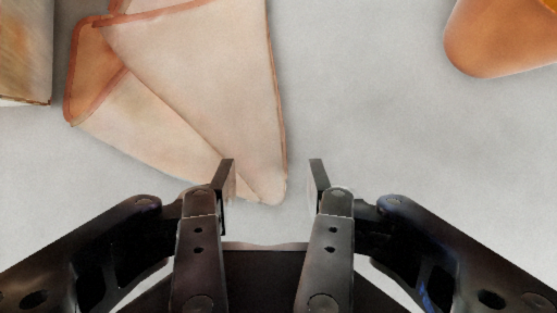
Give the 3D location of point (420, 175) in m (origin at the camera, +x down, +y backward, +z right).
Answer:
(0.012, -0.193, 0.089)

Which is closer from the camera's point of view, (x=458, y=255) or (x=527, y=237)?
(x=458, y=255)

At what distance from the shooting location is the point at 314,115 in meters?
0.200

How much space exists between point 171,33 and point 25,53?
0.082 metres

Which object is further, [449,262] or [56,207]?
[56,207]

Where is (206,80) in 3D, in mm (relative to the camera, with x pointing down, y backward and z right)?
(-49, -197, -46)

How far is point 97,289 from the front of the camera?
9.5cm

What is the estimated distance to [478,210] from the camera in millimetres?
190

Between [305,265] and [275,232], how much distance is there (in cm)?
12.0

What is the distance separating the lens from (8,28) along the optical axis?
6.41 inches

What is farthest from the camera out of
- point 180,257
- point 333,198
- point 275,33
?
point 275,33

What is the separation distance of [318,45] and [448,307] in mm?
168

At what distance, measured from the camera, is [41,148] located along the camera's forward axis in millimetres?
202

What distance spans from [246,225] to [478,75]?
6.81 inches

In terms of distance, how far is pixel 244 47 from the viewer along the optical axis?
0.198 metres

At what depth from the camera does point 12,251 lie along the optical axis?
7.64 inches

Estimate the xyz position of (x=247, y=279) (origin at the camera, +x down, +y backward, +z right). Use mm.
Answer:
(31, -76, -8)

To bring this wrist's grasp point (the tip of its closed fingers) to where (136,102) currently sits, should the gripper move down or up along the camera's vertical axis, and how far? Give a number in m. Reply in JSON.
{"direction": "up", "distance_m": 0.045}

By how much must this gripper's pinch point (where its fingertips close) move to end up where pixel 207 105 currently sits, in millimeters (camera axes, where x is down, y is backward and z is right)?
(-42, -33, -42)

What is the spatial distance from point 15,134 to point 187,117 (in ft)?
0.385

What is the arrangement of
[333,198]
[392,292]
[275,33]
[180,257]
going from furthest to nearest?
[275,33] → [392,292] → [333,198] → [180,257]

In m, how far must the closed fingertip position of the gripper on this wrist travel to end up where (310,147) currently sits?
0.046

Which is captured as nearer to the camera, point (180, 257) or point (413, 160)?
point (180, 257)

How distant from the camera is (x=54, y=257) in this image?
0.081 metres

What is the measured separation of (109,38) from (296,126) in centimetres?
13.7

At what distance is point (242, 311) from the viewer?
67 millimetres

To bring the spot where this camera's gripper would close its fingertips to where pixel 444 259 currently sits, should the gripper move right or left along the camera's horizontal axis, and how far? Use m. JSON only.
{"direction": "right", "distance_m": 0.050}
